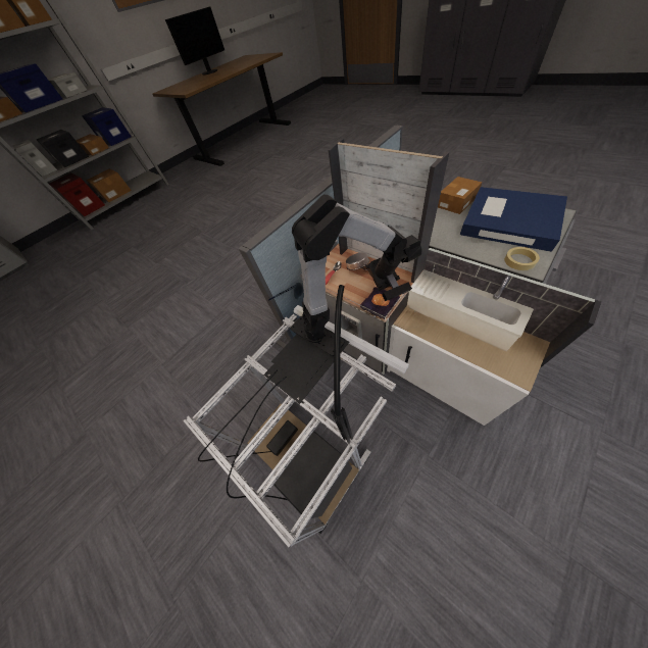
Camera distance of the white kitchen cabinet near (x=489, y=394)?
approximately 91.1 centimeters
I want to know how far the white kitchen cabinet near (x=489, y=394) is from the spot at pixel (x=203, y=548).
approximately 127.1 centimeters
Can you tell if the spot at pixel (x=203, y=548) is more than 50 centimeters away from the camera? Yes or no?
yes
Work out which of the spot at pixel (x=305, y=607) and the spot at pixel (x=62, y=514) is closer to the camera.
the spot at pixel (x=305, y=607)
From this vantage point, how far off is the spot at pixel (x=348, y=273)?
approximately 103.9 centimeters
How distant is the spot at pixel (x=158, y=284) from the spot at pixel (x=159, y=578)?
approximately 184.2 centimeters
